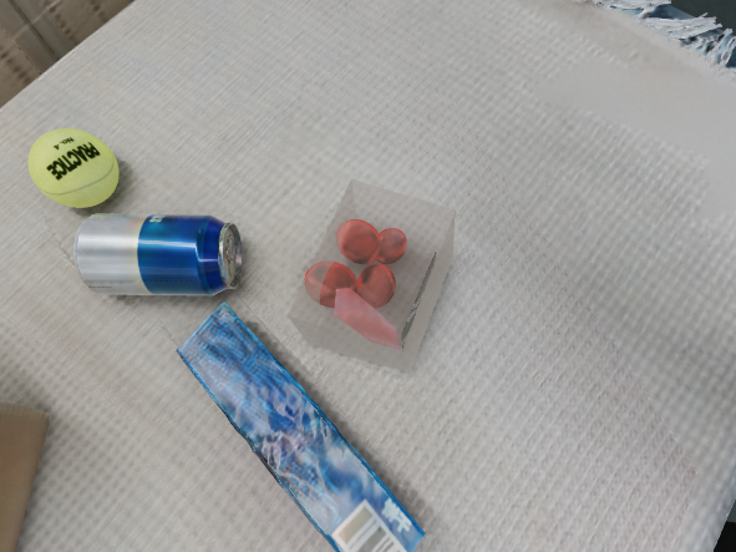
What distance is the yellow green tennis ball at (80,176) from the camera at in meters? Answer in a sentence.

The distance from the camera to the yellow green tennis ball at (80,176) is 0.380 m.

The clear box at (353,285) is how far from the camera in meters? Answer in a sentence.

The photo places the clear box at (353,285) at a depth of 0.309 m.

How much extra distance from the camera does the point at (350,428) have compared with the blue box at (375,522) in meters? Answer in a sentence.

Along the optical axis, the point at (350,428) is offset behind the blue box at (375,522) by 0.070 m.

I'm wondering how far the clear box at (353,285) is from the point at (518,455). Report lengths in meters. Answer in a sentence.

The clear box at (353,285) lies at a distance from the point at (518,455) of about 0.181 m.

